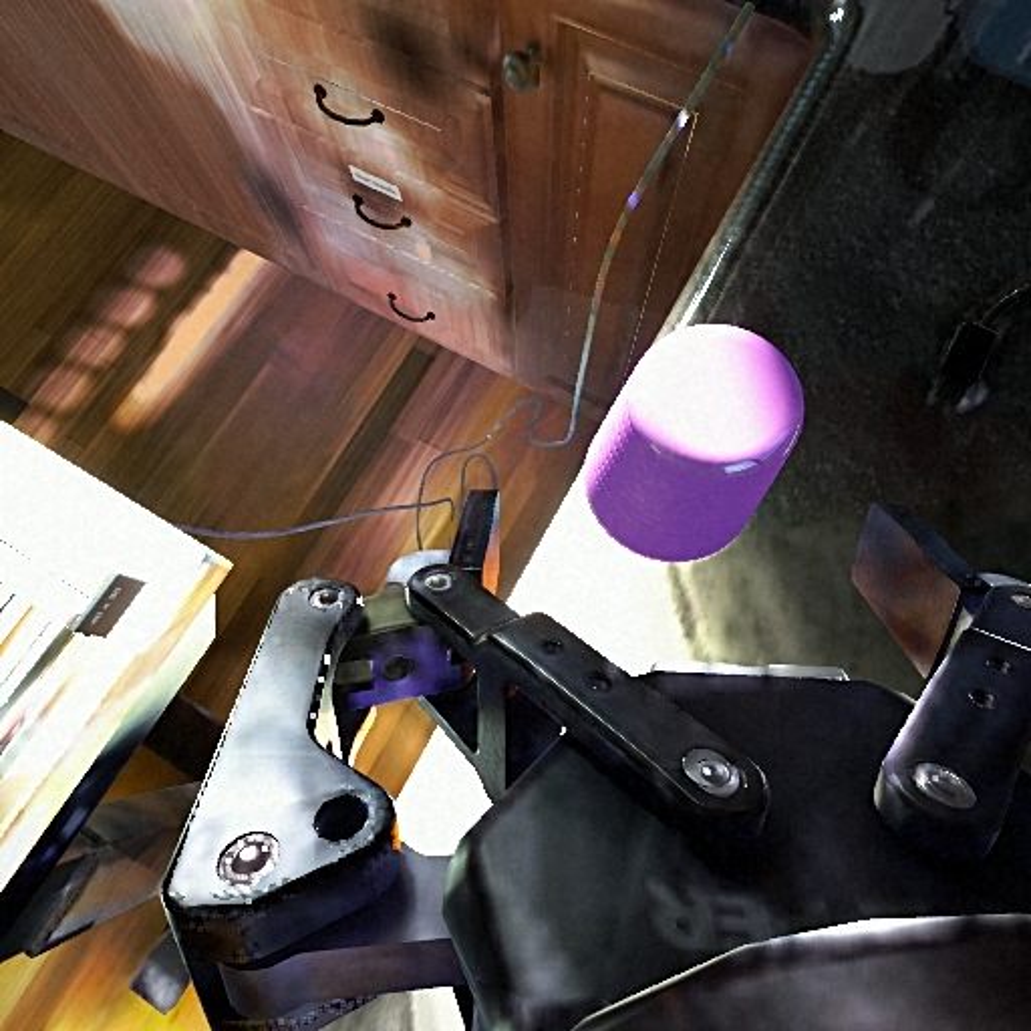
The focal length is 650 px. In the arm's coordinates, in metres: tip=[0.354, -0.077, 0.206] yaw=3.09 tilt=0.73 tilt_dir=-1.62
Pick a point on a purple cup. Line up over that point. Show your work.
Purple cup: at (655, 464)
Spot straight below the gripper: (614, 589)
Error right in the picture: about 0.004 m
Error up in the picture: about 0.029 m
Picture right, in the arm's axes = (cos(yaw), sin(yaw)) = (cos(3.09), sin(3.09)) = (-0.999, 0.052)
Picture up, in the arm's axes = (-sin(yaw), cos(yaw)) = (-0.052, -0.999)
Move = error right * picture right + error up * picture up = 0.004 * (-0.999, 0.052) + 0.029 * (-0.052, -0.999) = (-0.006, -0.029) m
Goal = tip + move = (0.354, -0.077) + (-0.006, -0.029) = (0.348, -0.106) m
Length of the move = sqrt((-0.006)^2 + (-0.029)^2) = 0.030 m
Lined up already (within 0.02 m)? 0.030 >= 0.02, so no
